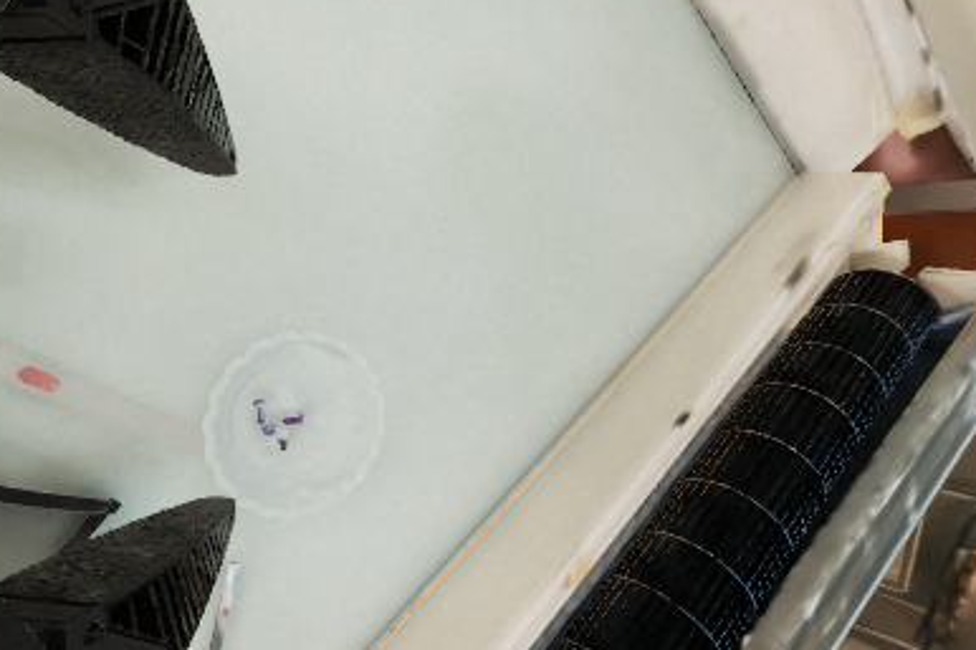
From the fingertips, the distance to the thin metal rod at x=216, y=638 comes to 0.162 m.
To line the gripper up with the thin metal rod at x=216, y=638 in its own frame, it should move 0.055 m to the left and 0.137 m down.
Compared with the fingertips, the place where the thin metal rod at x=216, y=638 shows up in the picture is lower.
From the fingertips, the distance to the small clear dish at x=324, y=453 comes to 0.113 m.
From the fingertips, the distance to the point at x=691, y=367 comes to 0.309 m.
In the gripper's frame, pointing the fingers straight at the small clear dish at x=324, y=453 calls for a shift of 0.012 m to the left and 0.053 m down.
